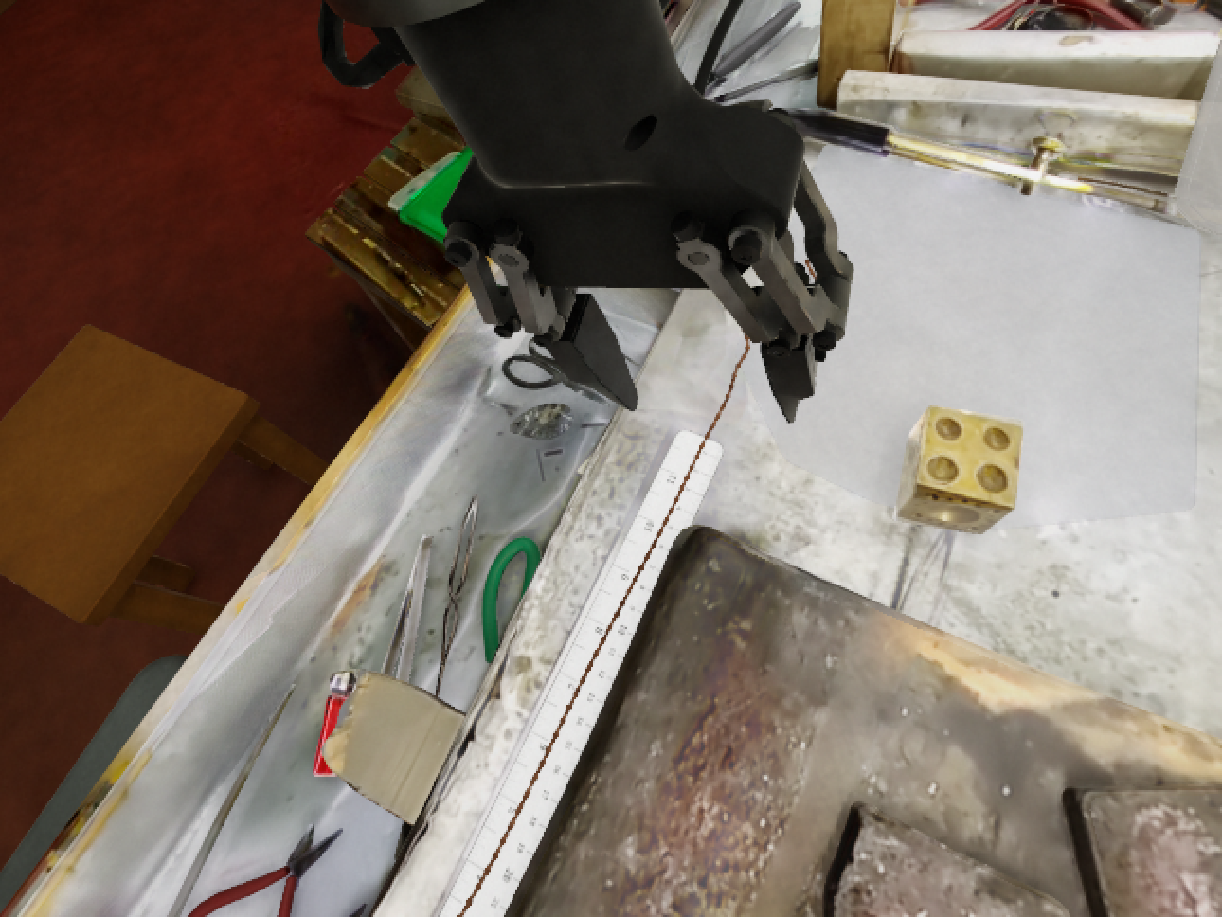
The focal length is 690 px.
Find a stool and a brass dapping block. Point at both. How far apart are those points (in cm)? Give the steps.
Stool: pixel (88, 427), depth ≈ 92.2 cm
Brass dapping block: pixel (959, 472), depth ≈ 27.8 cm
Offset across the image ≈ 85.5 cm
Depth offset = 92.2 - 27.8 = 64.4 cm
Distance = √(offset across the image² + depth offset²) = √(85.5² + 64.4²) = 107.0 cm
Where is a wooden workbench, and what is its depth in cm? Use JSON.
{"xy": [465, 413], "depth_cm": 63.5}
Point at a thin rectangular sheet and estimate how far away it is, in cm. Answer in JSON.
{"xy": [1039, 256], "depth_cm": 35.7}
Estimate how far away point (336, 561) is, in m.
0.549
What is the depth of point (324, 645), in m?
0.570
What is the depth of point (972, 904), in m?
0.214
